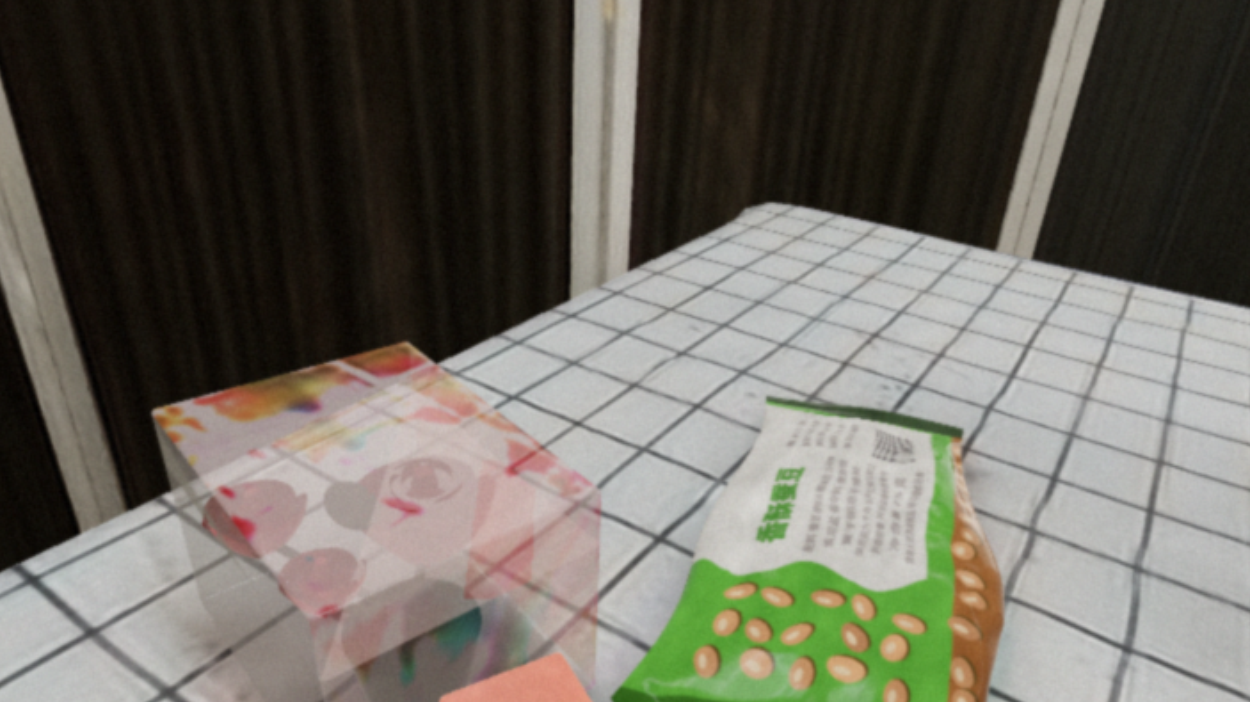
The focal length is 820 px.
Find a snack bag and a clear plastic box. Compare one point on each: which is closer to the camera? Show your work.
Snack bag: at (873, 678), depth ≈ 22.8 cm
Clear plastic box: at (368, 519), depth ≈ 19.4 cm
Depths: 19.4 < 22.8
Closer to the camera: clear plastic box
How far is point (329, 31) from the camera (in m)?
0.68
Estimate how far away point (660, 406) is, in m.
0.40
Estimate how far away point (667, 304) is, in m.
0.51
